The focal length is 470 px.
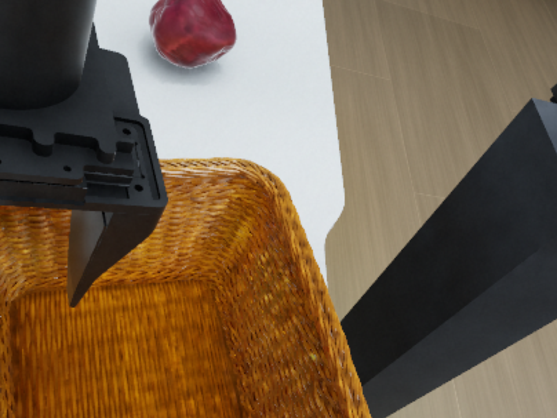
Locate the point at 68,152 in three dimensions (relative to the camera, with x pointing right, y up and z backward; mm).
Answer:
(-72, 18, -175)

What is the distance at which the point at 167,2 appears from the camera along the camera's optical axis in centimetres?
47.1

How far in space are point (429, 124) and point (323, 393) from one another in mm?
1825

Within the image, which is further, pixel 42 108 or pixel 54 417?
pixel 54 417

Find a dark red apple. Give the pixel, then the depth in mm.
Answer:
[181,25], 456 mm

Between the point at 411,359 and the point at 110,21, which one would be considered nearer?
the point at 110,21

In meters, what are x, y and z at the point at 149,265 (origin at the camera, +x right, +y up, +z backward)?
(-0.089, -0.041, -0.335)

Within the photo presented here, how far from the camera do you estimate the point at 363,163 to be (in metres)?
1.683

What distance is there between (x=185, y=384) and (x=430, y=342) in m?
0.392

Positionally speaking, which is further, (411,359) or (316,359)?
(411,359)

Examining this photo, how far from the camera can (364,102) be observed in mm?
1895

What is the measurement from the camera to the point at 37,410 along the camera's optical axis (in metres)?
0.270

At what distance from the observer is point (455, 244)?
1.775 ft

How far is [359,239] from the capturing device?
146.6 centimetres

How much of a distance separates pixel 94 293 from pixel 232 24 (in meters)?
0.290

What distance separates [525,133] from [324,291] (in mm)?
313

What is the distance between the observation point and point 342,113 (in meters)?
1.817

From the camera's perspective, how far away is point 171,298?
0.333 meters
